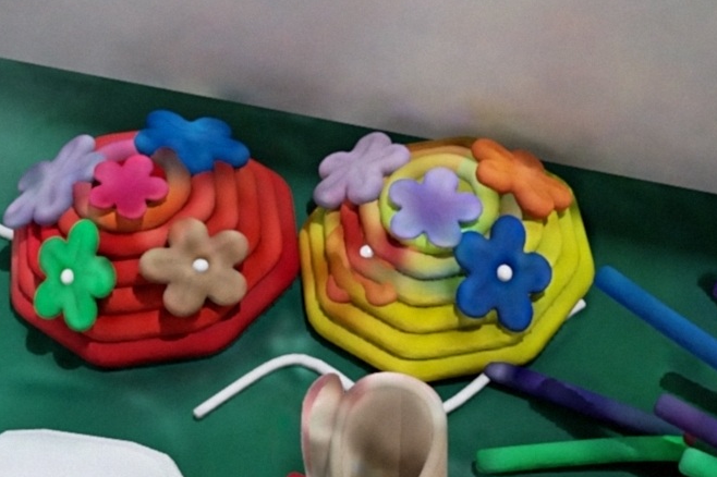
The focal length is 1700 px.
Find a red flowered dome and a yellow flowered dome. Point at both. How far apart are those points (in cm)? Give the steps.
Red flowered dome: at (181, 209), depth ≈ 46.2 cm
Yellow flowered dome: at (465, 247), depth ≈ 43.7 cm
Difference across the image ≈ 7.5 cm
Depth difference = 46.2 - 43.7 = 2.5 cm
Straight-line distance = sqrt(difference across the image^2 + depth difference^2) = sqrt(7.5^2 + 2.5^2) = 7.9 cm
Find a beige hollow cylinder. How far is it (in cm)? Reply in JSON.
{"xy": [357, 476], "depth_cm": 39.2}
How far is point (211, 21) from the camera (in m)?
0.499
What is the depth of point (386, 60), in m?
0.484
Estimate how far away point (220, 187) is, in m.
0.470
